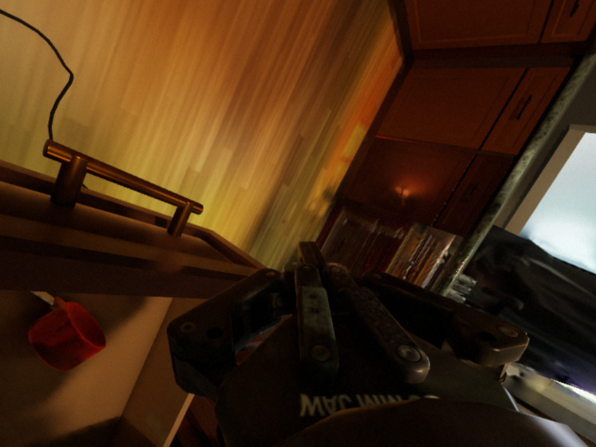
I need the approach-axis distance from the fingertips to the spot at [101, 203]. Approximately 5.4cm.
I need the approach-axis distance from the fingertips to the spot at [109, 397]. Approximately 5.4cm.
I need the approach-axis distance from the fingertips to the spot at [40, 443]. Approximately 0.7cm.
You're trying to reach the spot at [40, 443]. Move left or right? Going by the photo, left.
What planar nudge makes the fingers point straight at the spot at [109, 397]? The move is 22.2cm to the left and 22.1cm down.
